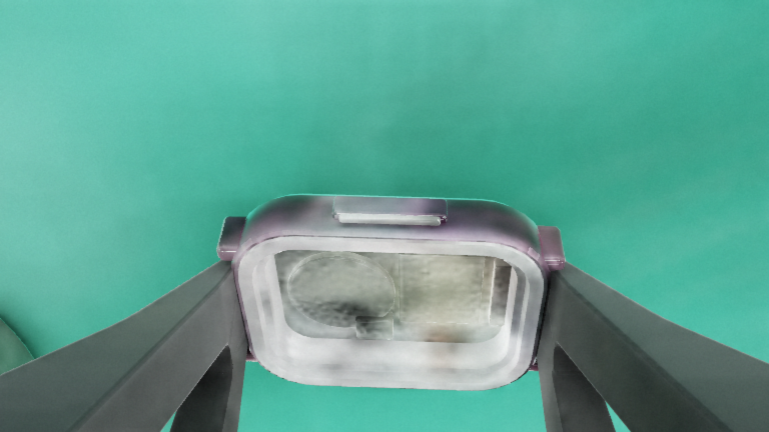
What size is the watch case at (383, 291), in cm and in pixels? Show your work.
Physical span ≈ 4.5 cm
Endpoints: (235, 287), (548, 297)
Span in the image = √((548 - 235)² + (297 - 287)²) = 313 px
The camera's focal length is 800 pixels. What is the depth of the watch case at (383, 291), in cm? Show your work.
Distance = focal length · physical span / span in the image = 800 · 4.5 / 313 = 11.5 cm
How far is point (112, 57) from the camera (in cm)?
12.8
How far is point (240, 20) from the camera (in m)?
0.12
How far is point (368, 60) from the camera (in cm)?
12.9
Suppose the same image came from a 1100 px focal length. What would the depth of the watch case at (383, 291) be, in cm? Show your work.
Distance = focal length · physical span / span in the image = 1100 · 4.5 / 313 = 15.8 cm
